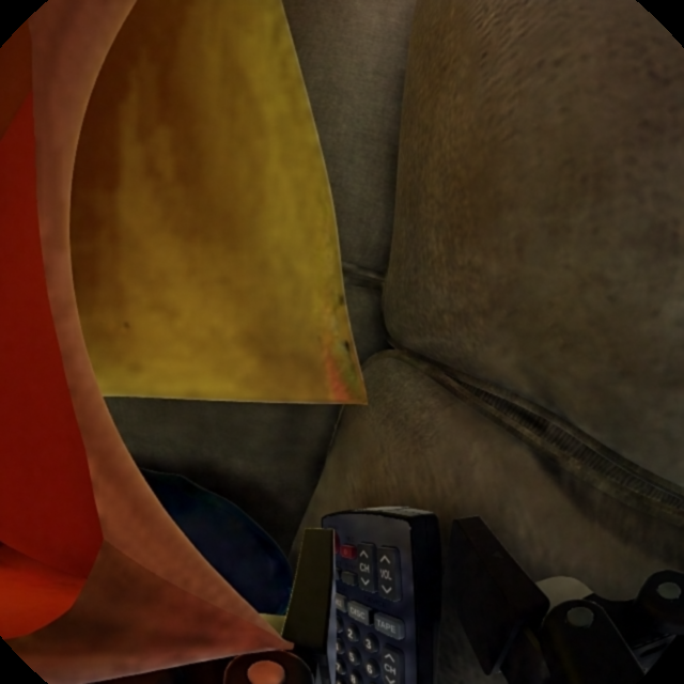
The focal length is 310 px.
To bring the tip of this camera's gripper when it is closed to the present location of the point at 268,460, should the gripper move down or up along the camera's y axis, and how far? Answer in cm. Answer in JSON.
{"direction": "down", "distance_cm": 2.1}

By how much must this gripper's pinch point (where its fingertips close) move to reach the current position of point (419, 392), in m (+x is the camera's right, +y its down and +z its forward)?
(0.022, -0.034, 0.068)

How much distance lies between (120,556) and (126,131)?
10.9 cm

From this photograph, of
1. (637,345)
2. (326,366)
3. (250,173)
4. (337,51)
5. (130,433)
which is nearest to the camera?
(637,345)

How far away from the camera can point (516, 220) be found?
65 millimetres

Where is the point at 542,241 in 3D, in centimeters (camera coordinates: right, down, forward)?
(4.7, -2.4, 6.0)

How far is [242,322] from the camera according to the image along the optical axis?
92mm

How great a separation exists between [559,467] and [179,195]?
0.150 metres

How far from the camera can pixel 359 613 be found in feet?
0.203

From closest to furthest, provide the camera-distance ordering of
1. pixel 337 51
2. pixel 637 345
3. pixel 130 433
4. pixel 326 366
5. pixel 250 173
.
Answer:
pixel 637 345
pixel 250 173
pixel 326 366
pixel 337 51
pixel 130 433

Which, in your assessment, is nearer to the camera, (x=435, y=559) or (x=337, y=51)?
(x=435, y=559)

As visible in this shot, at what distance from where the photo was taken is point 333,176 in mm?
170

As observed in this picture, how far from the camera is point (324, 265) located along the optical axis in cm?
9.7

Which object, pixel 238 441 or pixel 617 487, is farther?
pixel 238 441

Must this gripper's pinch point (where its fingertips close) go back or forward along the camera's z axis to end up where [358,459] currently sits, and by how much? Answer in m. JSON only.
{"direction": "forward", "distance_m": 0.069}

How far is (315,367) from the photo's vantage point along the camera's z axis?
0.104 metres

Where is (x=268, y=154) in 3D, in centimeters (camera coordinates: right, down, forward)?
(-2.3, -5.8, 8.2)

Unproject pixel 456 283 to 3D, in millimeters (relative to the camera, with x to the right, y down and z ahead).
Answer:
(39, -20, 99)

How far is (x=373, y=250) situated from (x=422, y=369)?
87 millimetres

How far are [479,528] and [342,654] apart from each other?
0.211 ft

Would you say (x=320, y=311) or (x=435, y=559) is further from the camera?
(x=320, y=311)

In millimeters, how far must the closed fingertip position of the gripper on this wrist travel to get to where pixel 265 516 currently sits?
168

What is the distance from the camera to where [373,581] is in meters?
0.062

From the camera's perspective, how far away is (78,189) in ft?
0.214

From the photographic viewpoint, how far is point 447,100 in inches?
2.88

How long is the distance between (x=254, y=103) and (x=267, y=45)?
34 mm

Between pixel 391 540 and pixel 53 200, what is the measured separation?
8.1cm
